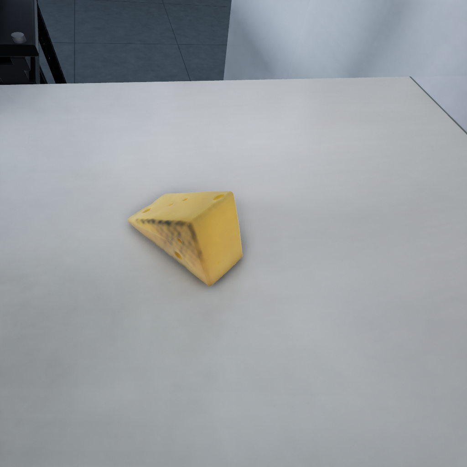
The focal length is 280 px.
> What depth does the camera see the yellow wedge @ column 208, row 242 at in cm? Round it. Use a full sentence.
From the viewpoint of this photo, the yellow wedge @ column 208, row 242 is 15 centimetres away.
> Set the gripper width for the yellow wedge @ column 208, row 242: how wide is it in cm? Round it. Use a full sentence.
The yellow wedge @ column 208, row 242 has a width of 7 centimetres.
